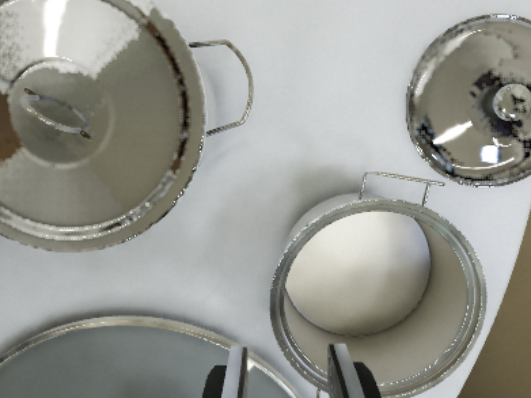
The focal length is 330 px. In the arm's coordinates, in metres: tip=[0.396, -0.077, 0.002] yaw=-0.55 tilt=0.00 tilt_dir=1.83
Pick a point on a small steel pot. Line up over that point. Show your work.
Small steel pot: pixel (341, 292)
Going straight down, the gripper lands at: (283, 321)
Offset right in the picture: about 0.035 m
Offset up in the picture: about -0.005 m (as if seen from straight overhead; perspective puts the point's pixel above the landing spot)
Picture right, in the arm's axes = (cos(yaw), sin(yaw)) = (cos(-0.55), sin(-0.55)) = (0.853, -0.523)
Picture up, in the arm's axes = (-sin(yaw), cos(yaw)) = (0.523, 0.853)
Move = offset right * picture right + offset up * picture up = 0.035 * (0.853, -0.523) + (-0.005) * (0.523, 0.853) = (0.027, -0.023) m
Goal = tip + move = (0.396, -0.077) + (0.027, -0.023) = (0.423, -0.100) m
Length of the move = sqrt(0.027^2 + (-0.023)^2) = 0.035 m
Lined up to begin with (within 0.02 m)? 0.035 >= 0.02, so no
